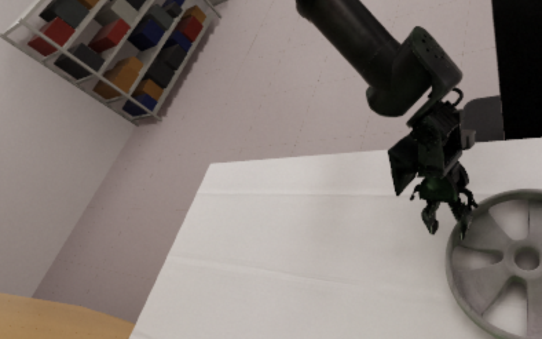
* **proximity winner point (196, 255) vs point (482, 291):** point (482, 291)
* **point (54, 338) distance from point (479, 258) (cm):** 147
* **point (506, 37) camera depth (cm):** 79
* **viewer distance to point (465, 126) (cm):** 132
* **point (54, 338) z distance from camera (cm):** 134
